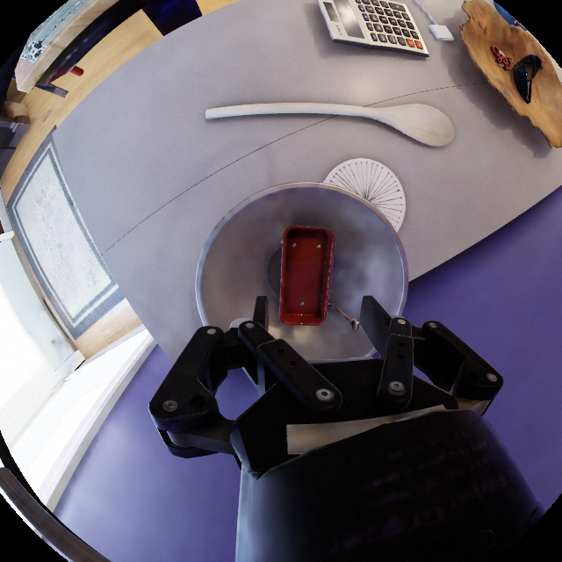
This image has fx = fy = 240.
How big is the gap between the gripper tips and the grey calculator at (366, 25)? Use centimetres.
The grey calculator at (366, 25) is 33.4 cm away.
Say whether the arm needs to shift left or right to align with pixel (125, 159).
I'd say left.
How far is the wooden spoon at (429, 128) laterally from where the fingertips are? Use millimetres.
Roughly 163 mm to the right for the wooden spoon at (429, 128).
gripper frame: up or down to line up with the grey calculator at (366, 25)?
For pointing at the grey calculator at (366, 25), the required vertical shift in gripper coordinates is up.
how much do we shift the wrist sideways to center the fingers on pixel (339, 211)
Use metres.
It comes to 0.034 m to the right.
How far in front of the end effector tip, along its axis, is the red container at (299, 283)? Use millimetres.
Still 82 mm.
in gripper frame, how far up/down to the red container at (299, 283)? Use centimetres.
The TCP, moving up or down in the gripper's own frame to center on the red container at (299, 283), needs to go 1.6 cm down.
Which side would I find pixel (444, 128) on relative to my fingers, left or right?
Right, I think.
